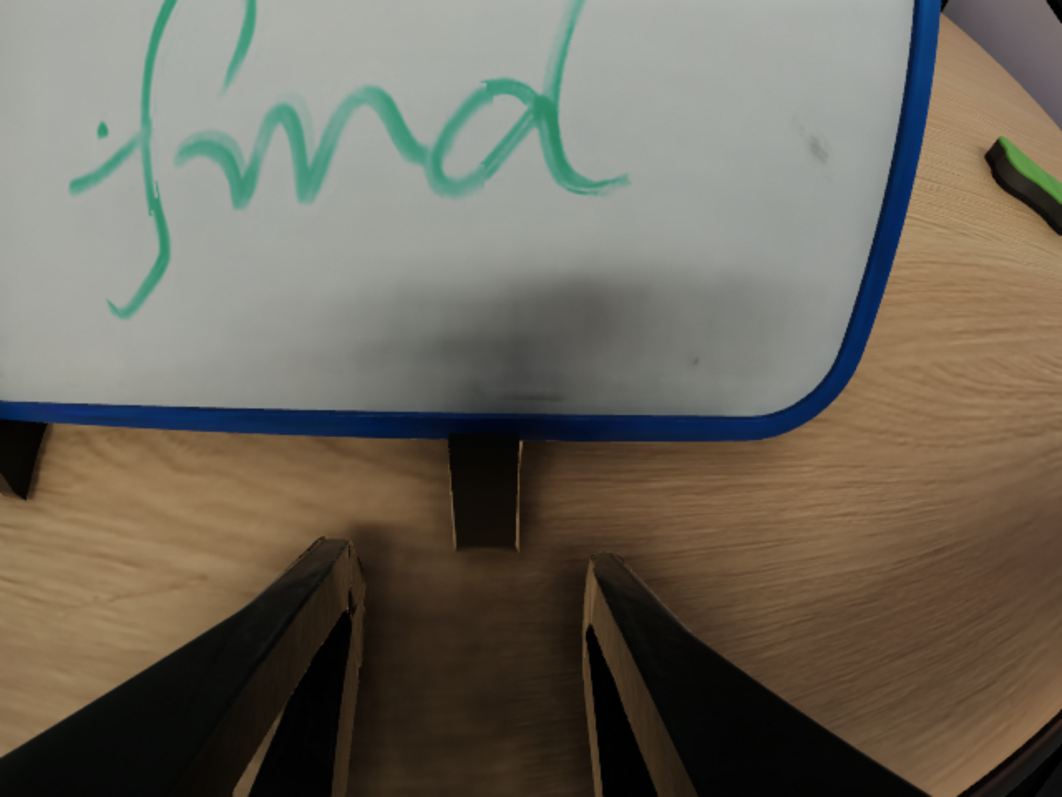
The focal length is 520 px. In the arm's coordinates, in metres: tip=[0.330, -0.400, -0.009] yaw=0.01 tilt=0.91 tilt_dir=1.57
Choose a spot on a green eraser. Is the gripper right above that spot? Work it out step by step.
Green eraser: pixel (1023, 186)
Spot straight below the gripper: (473, 578)
Error right in the image ~ 0.300 m
Error up in the image ~ 0.179 m
Image right, in the arm's axes = (cos(yaw), sin(yaw)) = (cos(0.01), sin(0.01)) = (1.000, 0.010)
Image up, in the arm's axes = (-sin(yaw), cos(yaw)) = (-0.010, 1.000)
Move = error right * image right + error up * image up = 0.300 * (1.000, 0.010) + 0.179 * (-0.010, 1.000) = (0.298, 0.182) m
Goal = tip + move = (0.330, -0.400) + (0.298, 0.182) = (0.628, -0.218) m
Distance to move = sqrt(0.298**2 + 0.182**2) = 0.349 m
Lined up (within 0.02 m)? 0.349 >= 0.02, so no
